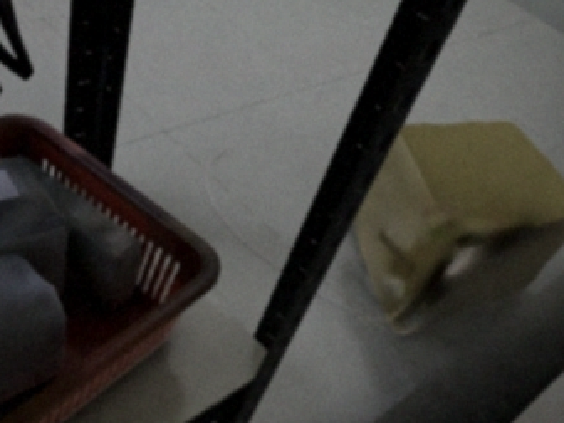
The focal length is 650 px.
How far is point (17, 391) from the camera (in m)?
0.494
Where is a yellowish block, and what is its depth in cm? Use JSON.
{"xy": [437, 249], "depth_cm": 127.9}
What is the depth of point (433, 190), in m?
1.328
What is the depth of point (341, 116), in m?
2.003
